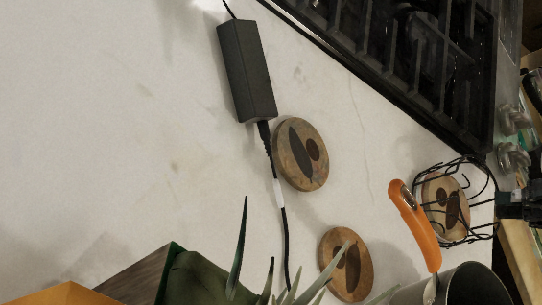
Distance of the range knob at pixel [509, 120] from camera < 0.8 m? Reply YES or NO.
NO.
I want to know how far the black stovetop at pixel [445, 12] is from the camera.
1.94 m.
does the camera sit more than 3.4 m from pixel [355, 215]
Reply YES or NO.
NO.
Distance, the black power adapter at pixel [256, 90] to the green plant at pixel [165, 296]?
0.43 m.
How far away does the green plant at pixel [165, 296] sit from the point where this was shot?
1.19 m.
